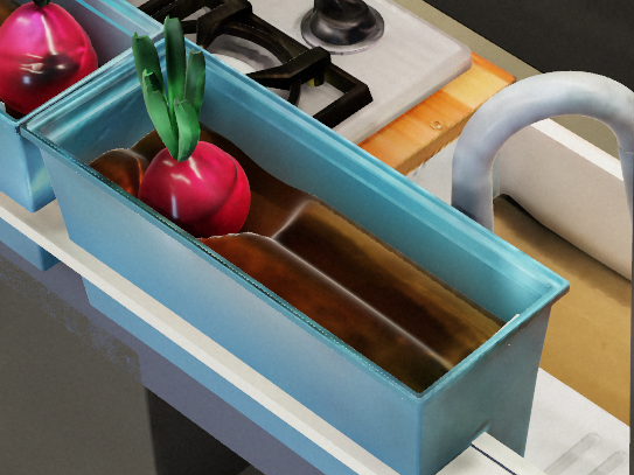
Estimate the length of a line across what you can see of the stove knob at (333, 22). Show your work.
Actual size ≈ 3.8 cm
Endpoints: (309, 22), (375, 22)
Size in pixels = 375 - 309 = 66 px
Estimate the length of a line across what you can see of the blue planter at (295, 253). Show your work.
Actual size ≈ 11.4 cm
Endpoints: (232, 353), (363, 149)
Size in pixels = sqrt((363 - 232)^2 + (353 - 149)^2) = 242 px
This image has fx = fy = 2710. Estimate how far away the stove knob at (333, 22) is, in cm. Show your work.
Depth = focal length * actual size / size in pixels = 2710 * 3.8 / 66 = 156.0 cm
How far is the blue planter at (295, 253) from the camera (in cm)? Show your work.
Depth = focal length * actual size / size in pixels = 2710 * 11.4 / 242 = 127.7 cm
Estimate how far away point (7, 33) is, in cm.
134.7
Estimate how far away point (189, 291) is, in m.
1.279
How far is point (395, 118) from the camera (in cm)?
154.5
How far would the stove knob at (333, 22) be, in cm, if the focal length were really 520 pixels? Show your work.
Depth = focal length * actual size / size in pixels = 520 * 3.8 / 66 = 29.9 cm
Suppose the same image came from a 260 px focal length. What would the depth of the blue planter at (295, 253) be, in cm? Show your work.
Depth = focal length * actual size / size in pixels = 260 * 11.4 / 242 = 12.2 cm
